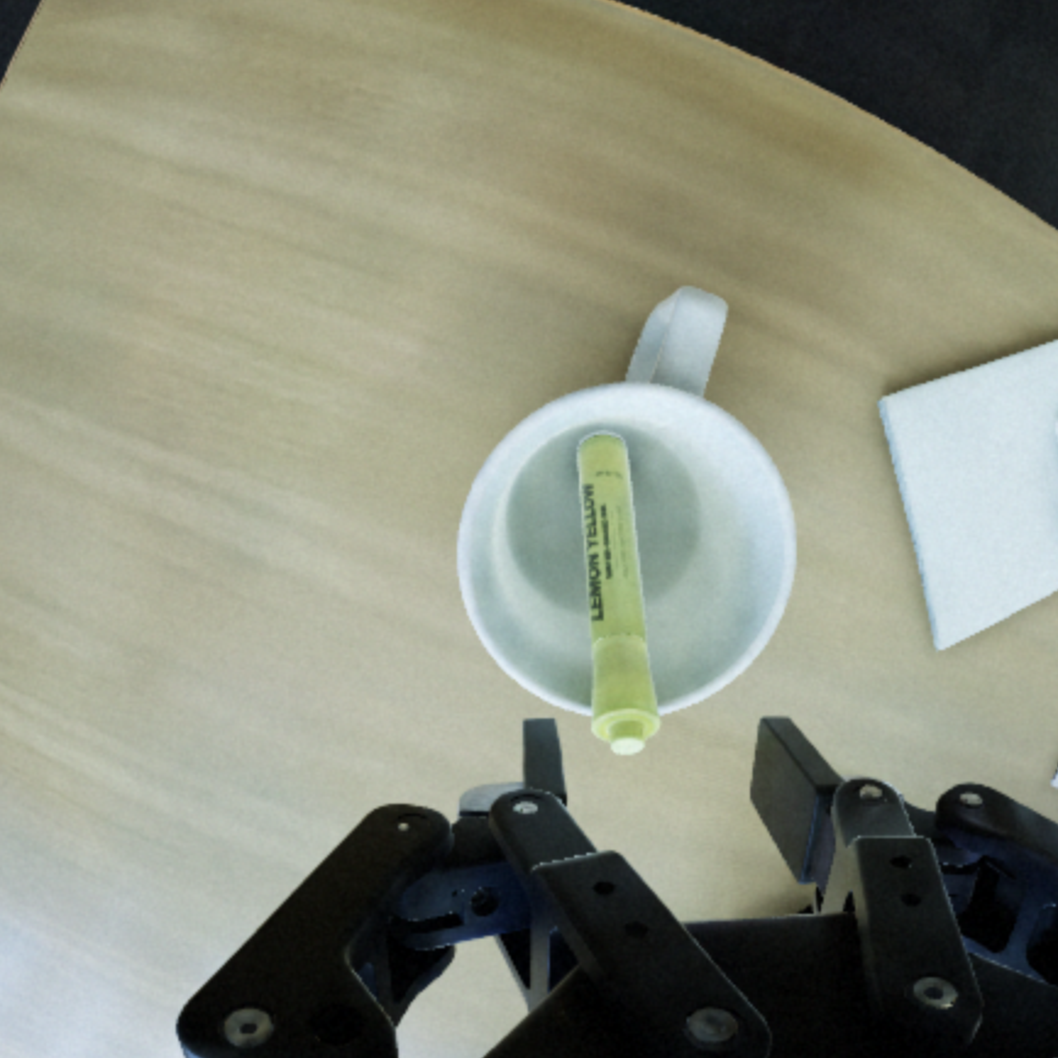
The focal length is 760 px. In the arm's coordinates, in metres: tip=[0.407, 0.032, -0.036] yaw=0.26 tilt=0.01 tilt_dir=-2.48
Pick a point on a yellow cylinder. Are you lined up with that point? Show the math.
Yellow cylinder: pixel (604, 582)
Going straight down, the gripper lands at: (634, 707)
Gap right in the image: about -0.005 m
Gap up in the image: about 0.025 m
Image right, in the arm's axes = (cos(yaw), sin(yaw)) = (cos(0.26), sin(0.26)) = (0.966, 0.257)
Image up, in the arm's axes = (-sin(yaw), cos(yaw)) = (-0.257, 0.966)
Move = gap right * image right + gap up * image up = -0.005 * (0.966, 0.257) + 0.025 * (-0.257, 0.966) = (-0.011, 0.023) m
Target = tip + move = (0.407, 0.032) + (-0.011, 0.023) = (0.396, 0.055) m
Distance to move = sqrt((-0.011)^2 + 0.023^2) = 0.025 m
Lined up (within 0.02 m)? 0.025 >= 0.02, so no
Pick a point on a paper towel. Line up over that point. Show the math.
Paper towel: pixel (951, 438)
Going straight down, the gripper lands at: (634, 707)
Gap right in the image: about 0.148 m
Gap up in the image: about 0.074 m
Image right, in the arm's axes = (cos(yaw), sin(yaw)) = (cos(0.26), sin(0.26)) = (0.966, 0.257)
Image up, in the arm's axes = (-sin(yaw), cos(yaw)) = (-0.257, 0.966)
Move = gap right * image right + gap up * image up = 0.148 * (0.966, 0.257) + 0.074 * (-0.257, 0.966) = (0.124, 0.110) m
Target = tip + move = (0.407, 0.032) + (0.124, 0.110) = (0.531, 0.142) m
Distance to move = sqrt(0.124^2 + 0.110^2) = 0.166 m
Lined up before the move (within 0.02 m)? 0.166 >= 0.02, so no
